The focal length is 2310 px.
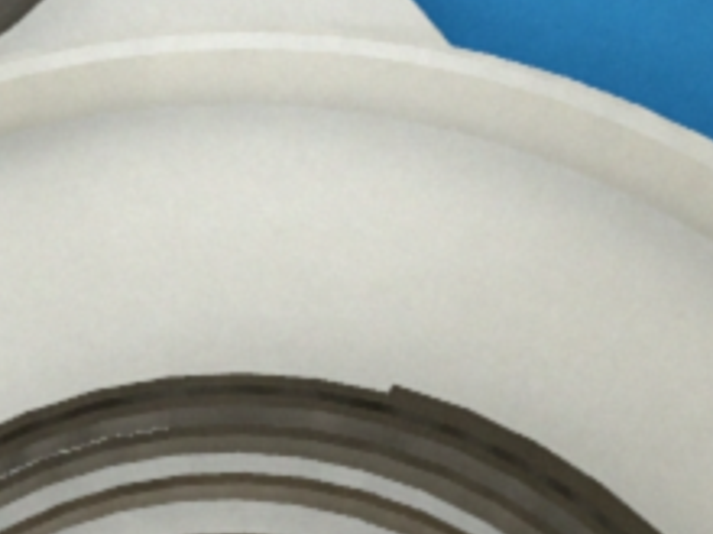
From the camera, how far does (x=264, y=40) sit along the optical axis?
13.6 cm

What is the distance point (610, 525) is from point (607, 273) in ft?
0.056

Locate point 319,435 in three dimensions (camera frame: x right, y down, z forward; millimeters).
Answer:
(-2, 10, 134)

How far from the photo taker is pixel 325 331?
0.141m

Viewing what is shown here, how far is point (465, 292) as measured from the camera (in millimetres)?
143

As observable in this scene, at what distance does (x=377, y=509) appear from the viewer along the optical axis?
134 millimetres

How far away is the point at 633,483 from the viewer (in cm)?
14.1

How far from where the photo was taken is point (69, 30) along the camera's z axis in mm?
137

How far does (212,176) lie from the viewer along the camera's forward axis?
14.3 cm

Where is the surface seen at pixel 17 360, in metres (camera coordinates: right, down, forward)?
(-0.020, 0.006, 0.138)

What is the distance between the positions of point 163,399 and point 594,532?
0.026 metres

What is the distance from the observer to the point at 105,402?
0.440ft

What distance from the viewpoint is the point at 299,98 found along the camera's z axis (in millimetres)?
144

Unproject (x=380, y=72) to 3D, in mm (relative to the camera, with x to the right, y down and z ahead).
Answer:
(1, -12, 139)
